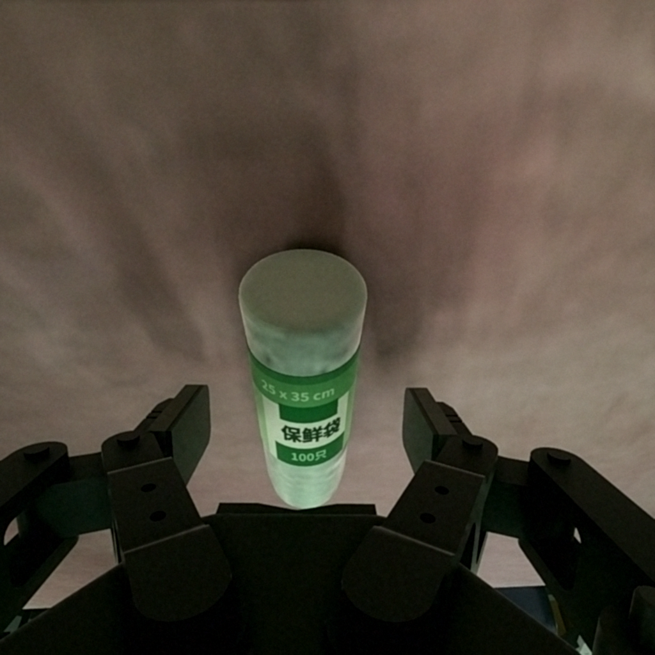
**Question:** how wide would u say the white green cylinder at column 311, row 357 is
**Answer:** My estimate is 3.3 cm.

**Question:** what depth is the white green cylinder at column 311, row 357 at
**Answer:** It's about 11.3 cm away.

